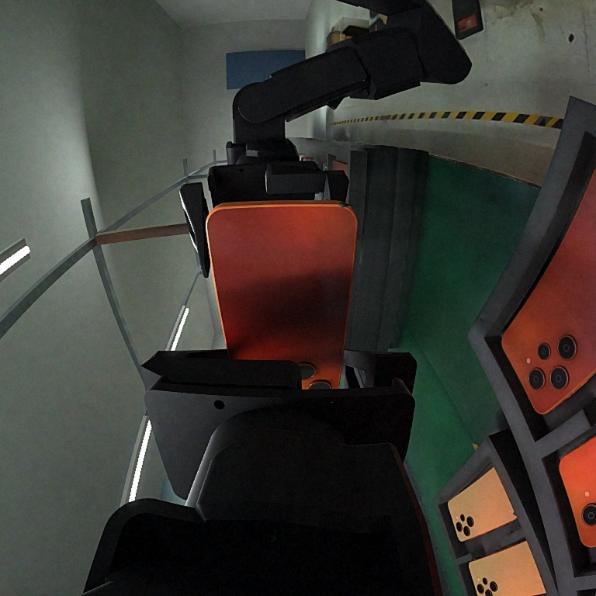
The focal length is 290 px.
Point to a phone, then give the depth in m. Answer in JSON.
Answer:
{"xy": [303, 303], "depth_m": 0.169}

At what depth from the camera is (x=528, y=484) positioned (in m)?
0.204

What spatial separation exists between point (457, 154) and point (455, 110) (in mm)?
265

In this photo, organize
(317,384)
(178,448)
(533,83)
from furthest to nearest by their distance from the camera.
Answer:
(533,83), (317,384), (178,448)

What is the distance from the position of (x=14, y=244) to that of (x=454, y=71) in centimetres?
122.6

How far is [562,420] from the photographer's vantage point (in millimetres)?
138

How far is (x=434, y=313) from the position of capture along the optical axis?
541 mm

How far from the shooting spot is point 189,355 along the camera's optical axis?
128mm

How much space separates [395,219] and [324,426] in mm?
527

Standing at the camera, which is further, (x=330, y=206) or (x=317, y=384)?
(x=317, y=384)

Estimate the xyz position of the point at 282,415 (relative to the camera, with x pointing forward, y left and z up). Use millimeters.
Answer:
(93, 5, -39)

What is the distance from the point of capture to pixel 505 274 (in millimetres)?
187

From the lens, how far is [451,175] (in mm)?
430

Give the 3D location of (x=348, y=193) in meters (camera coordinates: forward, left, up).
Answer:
(0.521, -0.095, 0.195)

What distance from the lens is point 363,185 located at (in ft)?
1.686

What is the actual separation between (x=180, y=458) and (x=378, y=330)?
634 mm

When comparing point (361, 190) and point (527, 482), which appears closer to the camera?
point (527, 482)

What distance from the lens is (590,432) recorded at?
109 millimetres
